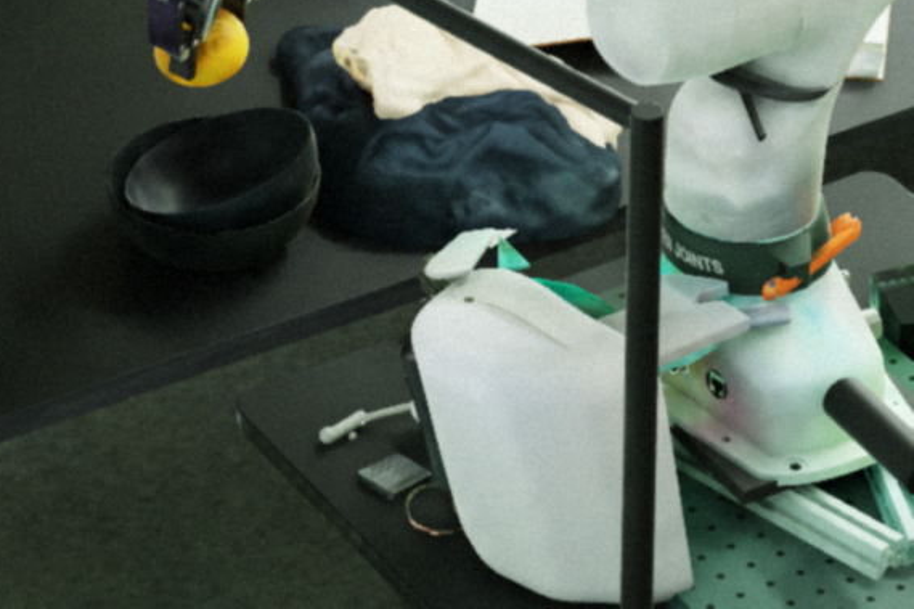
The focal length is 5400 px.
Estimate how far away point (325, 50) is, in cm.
448.7
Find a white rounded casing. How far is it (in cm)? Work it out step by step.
Position in the image: (532, 394)
Edges: (508, 578), (514, 249)
Span in pixels = √((514 - 508)² + (578 - 249)²) = 329 px
Physical span ≈ 24.7 cm
Depth = focal length · physical span / span in pixels = 5400 · 24.7 / 329 = 405.4 cm
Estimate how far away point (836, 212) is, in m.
4.215
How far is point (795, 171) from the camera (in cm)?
383.6
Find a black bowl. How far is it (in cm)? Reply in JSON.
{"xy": [216, 169], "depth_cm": 433.9}
